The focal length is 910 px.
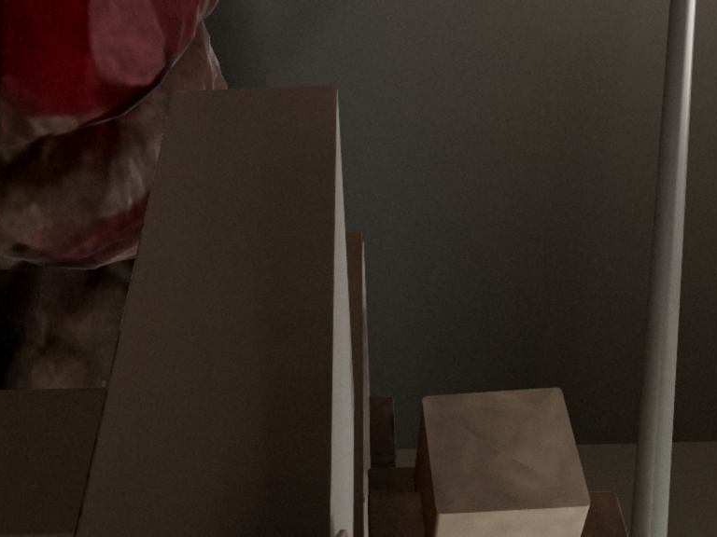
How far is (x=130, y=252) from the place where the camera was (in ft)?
5.758

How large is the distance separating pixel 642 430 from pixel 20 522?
85.8 centimetres

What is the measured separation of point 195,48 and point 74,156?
1.539 ft

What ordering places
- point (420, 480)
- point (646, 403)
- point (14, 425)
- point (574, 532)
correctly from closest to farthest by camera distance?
point (574, 532)
point (420, 480)
point (14, 425)
point (646, 403)

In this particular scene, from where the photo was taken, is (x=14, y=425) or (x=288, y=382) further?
(x=14, y=425)

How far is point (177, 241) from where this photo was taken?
0.777ft

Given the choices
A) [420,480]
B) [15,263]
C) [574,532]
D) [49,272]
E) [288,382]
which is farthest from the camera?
[49,272]

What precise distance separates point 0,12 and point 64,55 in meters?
0.127

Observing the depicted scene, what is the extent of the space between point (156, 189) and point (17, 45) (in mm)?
1399

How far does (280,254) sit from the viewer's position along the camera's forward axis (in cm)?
23.2

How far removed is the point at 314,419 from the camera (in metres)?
0.197

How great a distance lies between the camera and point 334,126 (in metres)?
0.267

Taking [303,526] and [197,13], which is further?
[197,13]

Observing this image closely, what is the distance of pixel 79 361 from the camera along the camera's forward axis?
6.026 feet

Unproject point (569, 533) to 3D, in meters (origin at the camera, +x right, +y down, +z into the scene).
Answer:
(0.075, 0.095, 0.327)

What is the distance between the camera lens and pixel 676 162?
4.135 feet

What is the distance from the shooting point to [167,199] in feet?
0.814

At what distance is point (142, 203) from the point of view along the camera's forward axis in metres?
1.614

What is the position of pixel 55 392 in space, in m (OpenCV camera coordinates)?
(-0.137, 0.056, 0.412)

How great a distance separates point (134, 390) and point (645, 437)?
95.2 cm

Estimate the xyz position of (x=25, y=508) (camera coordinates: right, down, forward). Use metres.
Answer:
(-0.130, 0.094, 0.358)

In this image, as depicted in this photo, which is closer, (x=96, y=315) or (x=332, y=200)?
(x=332, y=200)
